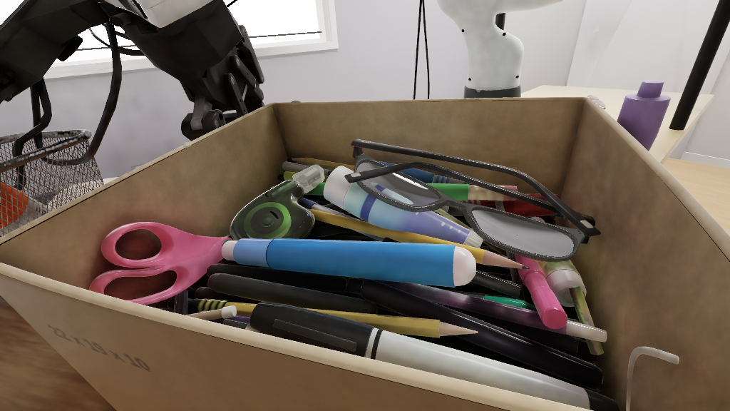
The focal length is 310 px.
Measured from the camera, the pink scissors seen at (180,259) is 17 cm away.
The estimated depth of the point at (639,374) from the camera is 10 cm.
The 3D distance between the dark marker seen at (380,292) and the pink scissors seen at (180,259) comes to 11 cm.
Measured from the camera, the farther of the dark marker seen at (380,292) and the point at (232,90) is the point at (232,90).
